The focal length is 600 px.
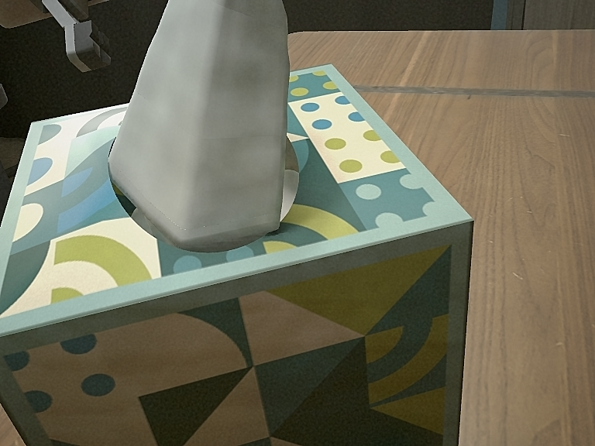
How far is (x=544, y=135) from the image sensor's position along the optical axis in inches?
23.19

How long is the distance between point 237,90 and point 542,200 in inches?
16.84

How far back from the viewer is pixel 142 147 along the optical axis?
0.151 metres

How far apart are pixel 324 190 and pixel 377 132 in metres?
0.034

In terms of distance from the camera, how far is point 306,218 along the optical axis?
14.2cm

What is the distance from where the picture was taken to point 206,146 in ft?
0.434

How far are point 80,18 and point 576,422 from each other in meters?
0.346

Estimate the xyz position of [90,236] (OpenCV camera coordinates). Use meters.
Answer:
(-0.048, 0.003, 0.140)

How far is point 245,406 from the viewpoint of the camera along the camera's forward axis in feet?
0.489

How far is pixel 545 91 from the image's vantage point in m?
0.670

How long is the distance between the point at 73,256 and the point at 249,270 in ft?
0.135

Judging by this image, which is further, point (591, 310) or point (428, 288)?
point (591, 310)

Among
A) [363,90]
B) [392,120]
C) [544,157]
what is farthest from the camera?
[363,90]

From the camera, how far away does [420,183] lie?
5.89 inches

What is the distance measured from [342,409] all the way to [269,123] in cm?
7.9

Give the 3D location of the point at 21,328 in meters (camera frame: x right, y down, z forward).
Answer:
(-0.056, 0.021, 0.121)

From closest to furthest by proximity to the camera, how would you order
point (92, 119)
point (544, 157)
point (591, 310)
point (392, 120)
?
point (92, 119), point (591, 310), point (544, 157), point (392, 120)

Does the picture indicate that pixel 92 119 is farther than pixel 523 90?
No

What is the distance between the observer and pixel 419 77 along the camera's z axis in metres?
0.742

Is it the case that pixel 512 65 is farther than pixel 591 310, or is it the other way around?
pixel 512 65

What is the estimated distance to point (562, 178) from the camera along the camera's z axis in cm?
52.4

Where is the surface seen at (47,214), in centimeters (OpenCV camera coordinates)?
(-6.3, -0.2, 15.2)

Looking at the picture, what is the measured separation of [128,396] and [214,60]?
0.078 meters
